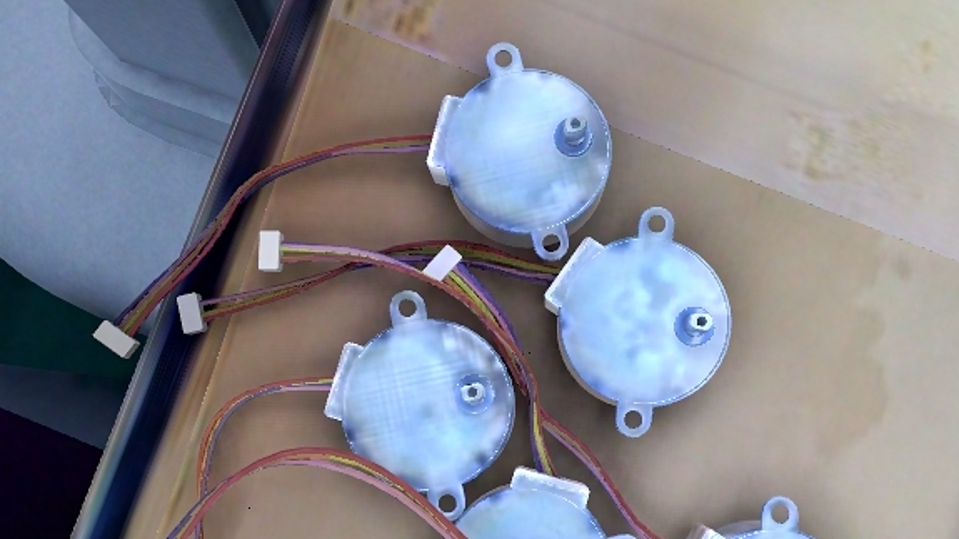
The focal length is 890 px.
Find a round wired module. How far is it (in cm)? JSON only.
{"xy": [629, 346], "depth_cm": 19.2}
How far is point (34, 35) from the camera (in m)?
0.708
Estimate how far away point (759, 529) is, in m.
0.189
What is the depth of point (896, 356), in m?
0.210
